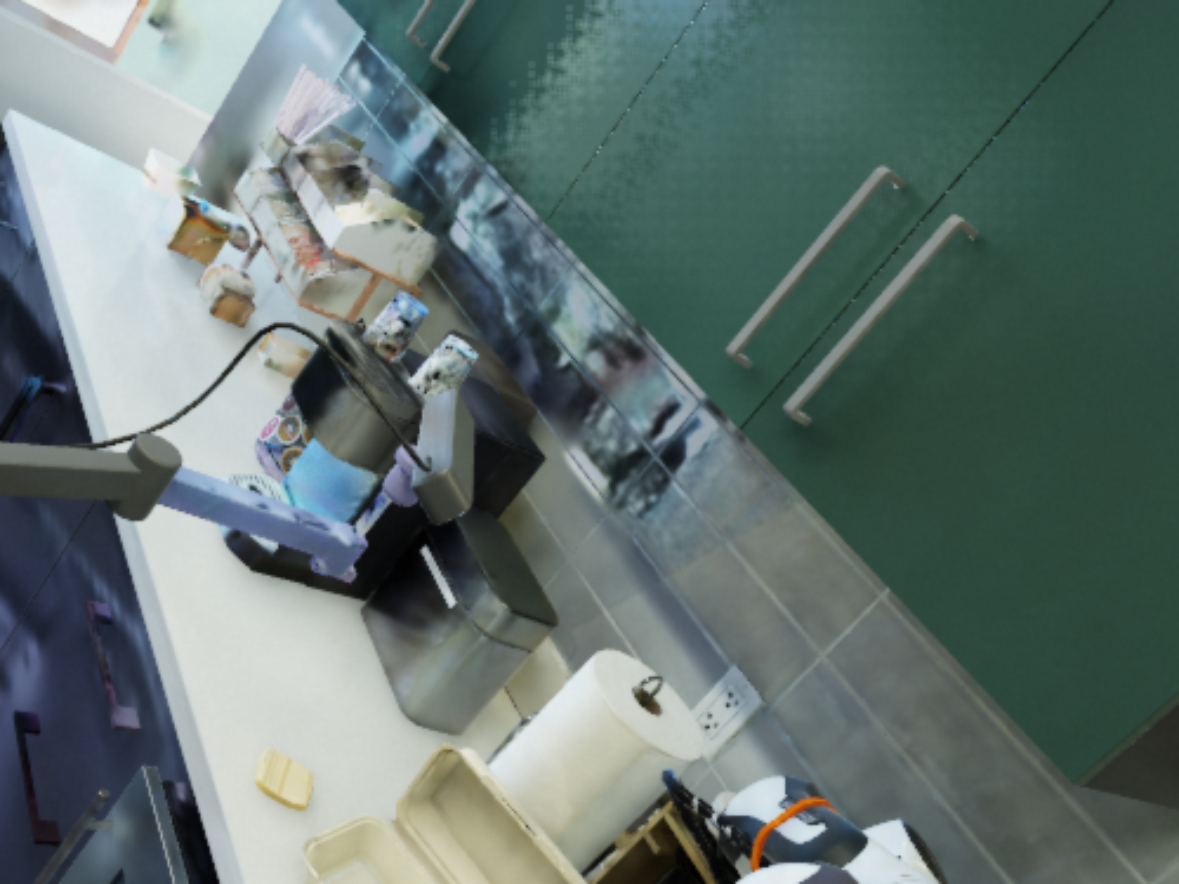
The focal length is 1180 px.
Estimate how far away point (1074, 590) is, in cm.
91.6
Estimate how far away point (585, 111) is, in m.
1.506
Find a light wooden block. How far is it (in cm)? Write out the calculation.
Position in the image: (284, 774)
Endpoints: (257, 765), (311, 795)
Span in pixels = √((311 − 257)² + (795 − 765)²) = 62 px
True span ≈ 7.0 cm
Distance from the camera = focal length × true span / span in pixels = 1180 × 7.0 / 62 = 133.2 cm
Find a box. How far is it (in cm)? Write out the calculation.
Position in the image: (185, 220)
Endpoints: (163, 214), (247, 251)
Span in pixels = √((247 − 163)² + (251 − 214)²) = 92 px
True span ≈ 18.9 cm
Distance from the camera = focal length × true span / span in pixels = 1180 × 18.9 / 92 = 242.4 cm
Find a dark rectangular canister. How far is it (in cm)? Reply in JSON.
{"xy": [465, 670], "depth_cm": 152.6}
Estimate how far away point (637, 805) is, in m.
1.218
